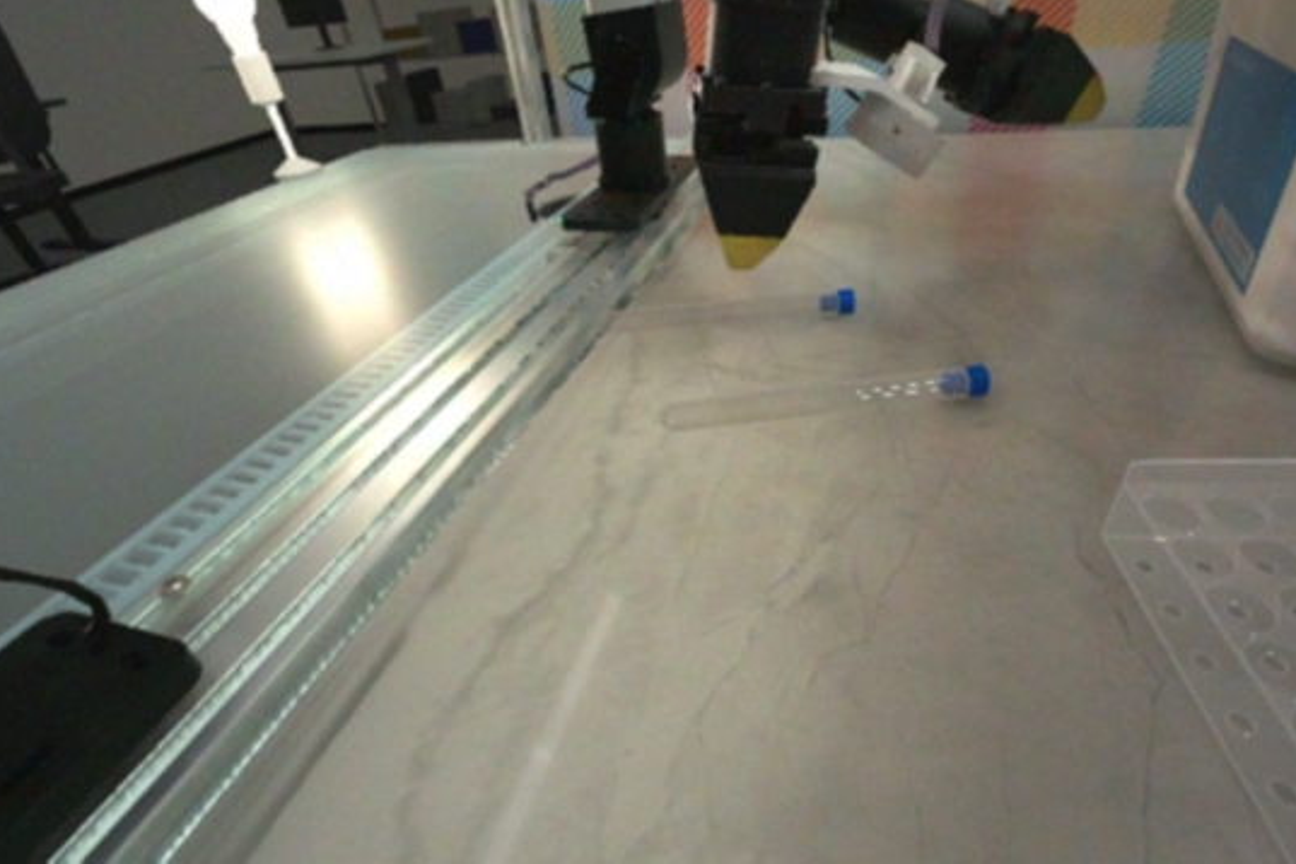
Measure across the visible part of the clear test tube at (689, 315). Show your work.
True size ≈ 15.1 cm
Opposite edges: (598, 323), (839, 302)
Size in pixels = √((839 − 598)² + (323 − 302)²) = 242 px
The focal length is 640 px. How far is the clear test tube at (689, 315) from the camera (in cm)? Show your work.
Depth = focal length × true size / size in pixels = 640 × 15.1 / 242 = 39.9 cm
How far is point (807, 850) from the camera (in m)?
0.17
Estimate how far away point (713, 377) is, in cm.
36.1
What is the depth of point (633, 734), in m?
0.20
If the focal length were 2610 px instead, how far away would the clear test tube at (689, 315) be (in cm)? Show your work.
Depth = focal length × true size / size in pixels = 2610 × 15.1 / 242 = 162.9 cm
